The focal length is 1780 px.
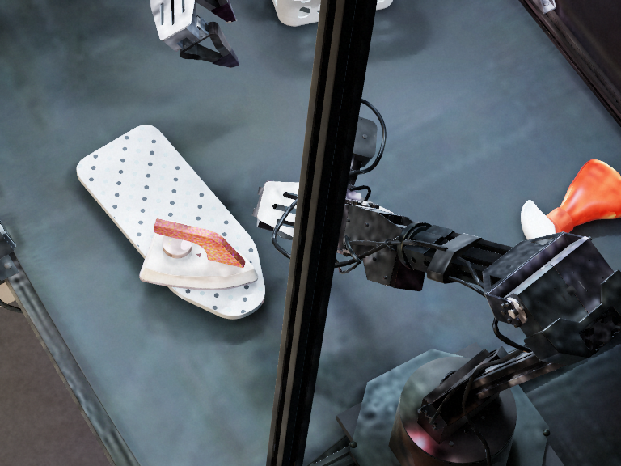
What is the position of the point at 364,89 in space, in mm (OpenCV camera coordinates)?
(66, -177, 2193)

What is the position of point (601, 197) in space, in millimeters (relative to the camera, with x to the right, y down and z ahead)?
(341, -41, 2091)

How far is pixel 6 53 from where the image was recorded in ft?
7.174

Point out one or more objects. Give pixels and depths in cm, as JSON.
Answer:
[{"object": "iron", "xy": [175, 242], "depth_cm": 199.1}, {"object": "white ironing board", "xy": [140, 192], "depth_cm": 206.2}]

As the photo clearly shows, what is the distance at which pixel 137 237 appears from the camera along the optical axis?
2.031m

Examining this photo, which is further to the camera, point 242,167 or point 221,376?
point 242,167

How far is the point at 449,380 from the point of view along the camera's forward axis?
1816 millimetres

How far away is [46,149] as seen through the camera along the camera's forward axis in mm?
2119

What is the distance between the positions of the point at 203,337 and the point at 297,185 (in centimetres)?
22.7

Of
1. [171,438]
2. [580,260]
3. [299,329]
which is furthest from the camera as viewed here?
[171,438]

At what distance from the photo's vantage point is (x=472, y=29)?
2.251 metres

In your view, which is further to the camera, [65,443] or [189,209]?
[65,443]

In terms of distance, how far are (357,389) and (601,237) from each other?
1.174ft

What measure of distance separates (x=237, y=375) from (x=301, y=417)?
28.91 inches

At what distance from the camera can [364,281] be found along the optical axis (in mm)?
2054

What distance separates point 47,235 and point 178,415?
275mm

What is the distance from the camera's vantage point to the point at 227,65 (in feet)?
6.644

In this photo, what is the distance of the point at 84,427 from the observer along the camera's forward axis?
2.759m
